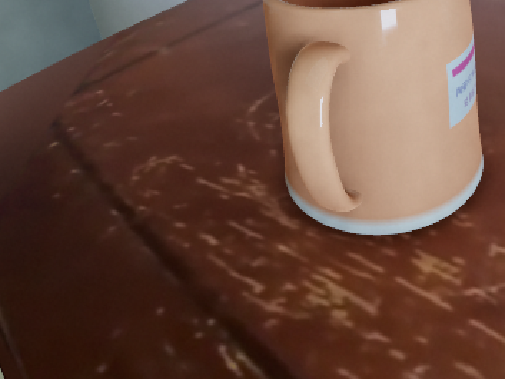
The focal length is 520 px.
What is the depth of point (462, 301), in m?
0.178
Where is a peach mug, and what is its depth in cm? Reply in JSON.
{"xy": [368, 13], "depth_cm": 16.7}
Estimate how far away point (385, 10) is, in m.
0.166
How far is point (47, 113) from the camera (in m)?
0.382
